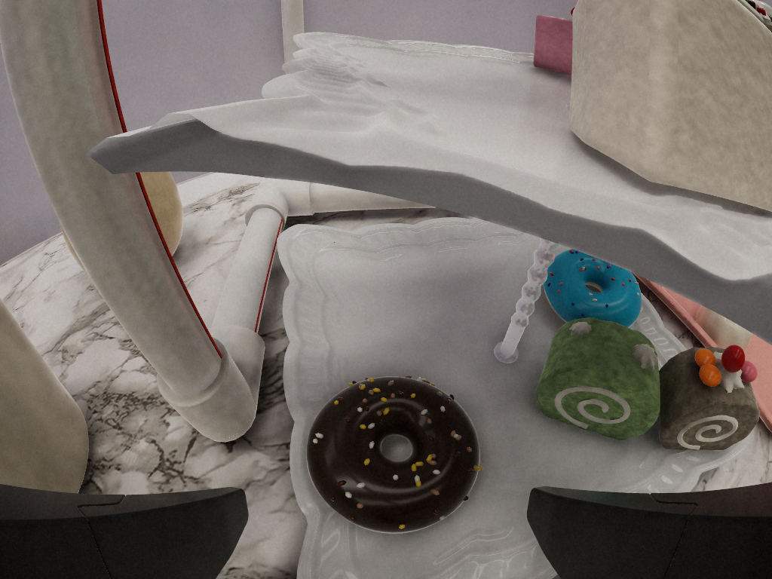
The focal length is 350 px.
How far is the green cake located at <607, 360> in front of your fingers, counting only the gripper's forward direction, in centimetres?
4.2 centimetres
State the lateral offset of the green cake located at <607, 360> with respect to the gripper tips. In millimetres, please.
Right by 91 millimetres
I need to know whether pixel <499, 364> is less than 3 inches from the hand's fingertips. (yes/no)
No
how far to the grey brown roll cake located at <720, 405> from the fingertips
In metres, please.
0.143 metres
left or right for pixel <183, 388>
Left
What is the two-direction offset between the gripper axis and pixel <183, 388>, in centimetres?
Left by 7.3 centimetres, up by 2.4 centimetres
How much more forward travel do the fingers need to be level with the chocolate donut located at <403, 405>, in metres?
0.052 metres
